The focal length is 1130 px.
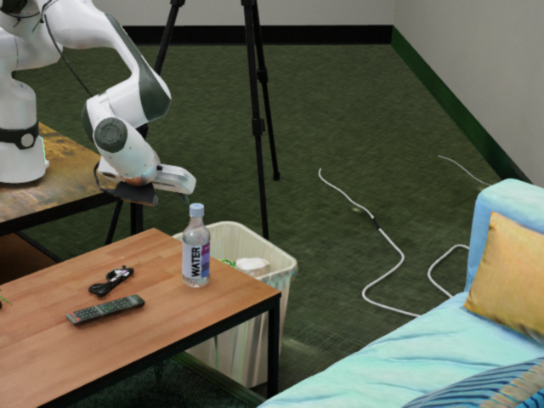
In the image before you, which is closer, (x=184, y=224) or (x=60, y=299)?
(x=60, y=299)

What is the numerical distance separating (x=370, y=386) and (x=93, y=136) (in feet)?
2.526

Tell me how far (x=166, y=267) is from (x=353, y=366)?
1.829ft

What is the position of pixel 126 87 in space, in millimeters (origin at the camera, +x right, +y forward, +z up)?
(-295, 2283, 235)

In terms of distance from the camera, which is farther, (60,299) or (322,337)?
(322,337)

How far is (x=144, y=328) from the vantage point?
97.08 inches

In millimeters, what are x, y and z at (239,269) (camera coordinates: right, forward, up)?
(-88, 3039, -175)

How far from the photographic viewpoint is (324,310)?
11.412ft

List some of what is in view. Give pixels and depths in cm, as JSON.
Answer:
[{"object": "black sunglasses", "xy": [104, 288], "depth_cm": 258.7}, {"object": "tripod", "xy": [249, 14], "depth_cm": 343.1}, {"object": "dark grey remote control", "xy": [99, 314], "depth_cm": 247.7}, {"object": "bottle", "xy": [195, 271], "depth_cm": 261.4}]

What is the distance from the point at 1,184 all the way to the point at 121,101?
75.6cm

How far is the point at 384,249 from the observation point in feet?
12.704

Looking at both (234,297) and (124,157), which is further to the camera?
(234,297)

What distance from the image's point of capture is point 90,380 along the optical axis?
7.471ft

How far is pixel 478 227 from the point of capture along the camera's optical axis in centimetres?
271.9

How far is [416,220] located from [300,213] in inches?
16.52

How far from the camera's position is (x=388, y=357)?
2.468 m

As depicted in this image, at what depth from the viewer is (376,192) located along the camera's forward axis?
4303mm

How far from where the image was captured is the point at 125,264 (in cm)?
272.8
